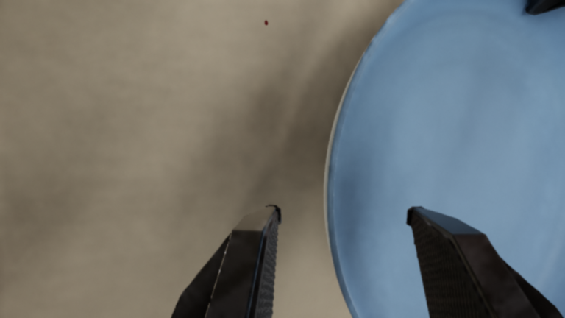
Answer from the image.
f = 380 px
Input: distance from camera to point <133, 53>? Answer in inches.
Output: About 6.8 inches from the camera.
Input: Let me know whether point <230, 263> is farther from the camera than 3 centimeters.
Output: yes
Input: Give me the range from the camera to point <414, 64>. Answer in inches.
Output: Depth: 6.9 inches.
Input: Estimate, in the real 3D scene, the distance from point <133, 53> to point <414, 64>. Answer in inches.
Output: My estimate is 5.0 inches.
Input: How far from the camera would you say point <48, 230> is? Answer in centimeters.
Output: 16.0 centimeters, roughly.
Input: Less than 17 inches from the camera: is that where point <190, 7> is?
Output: yes
